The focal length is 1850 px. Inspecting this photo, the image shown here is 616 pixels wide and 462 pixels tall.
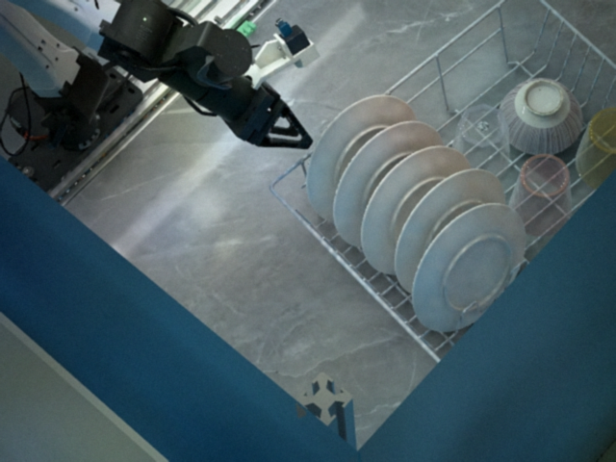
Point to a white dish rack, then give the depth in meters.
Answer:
[391,89], 2.360 meters

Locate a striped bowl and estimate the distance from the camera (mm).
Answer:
(548, 108), 2382 mm

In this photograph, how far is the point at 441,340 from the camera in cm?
233.7

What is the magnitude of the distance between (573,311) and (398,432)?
0.298 meters

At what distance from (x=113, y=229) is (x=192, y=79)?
13.25 inches

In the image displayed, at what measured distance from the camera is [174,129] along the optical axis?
2482 mm

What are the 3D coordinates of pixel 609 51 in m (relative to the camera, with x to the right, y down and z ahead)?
(0.408, -0.243, 2.504)

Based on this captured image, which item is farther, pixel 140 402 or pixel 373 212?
pixel 373 212

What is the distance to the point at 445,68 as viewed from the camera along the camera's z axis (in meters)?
2.504

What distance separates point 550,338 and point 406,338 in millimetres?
769

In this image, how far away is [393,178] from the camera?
2259mm

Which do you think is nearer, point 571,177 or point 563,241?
point 563,241

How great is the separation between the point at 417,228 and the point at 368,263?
157 mm

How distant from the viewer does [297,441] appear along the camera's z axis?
1385 millimetres

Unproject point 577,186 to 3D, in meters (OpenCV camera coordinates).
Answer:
(0.353, -0.059, 2.420)

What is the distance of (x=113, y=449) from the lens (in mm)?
1443

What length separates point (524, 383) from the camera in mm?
1613

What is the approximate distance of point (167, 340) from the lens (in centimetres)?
145.1

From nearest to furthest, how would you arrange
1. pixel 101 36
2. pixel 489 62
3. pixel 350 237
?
pixel 101 36 < pixel 350 237 < pixel 489 62
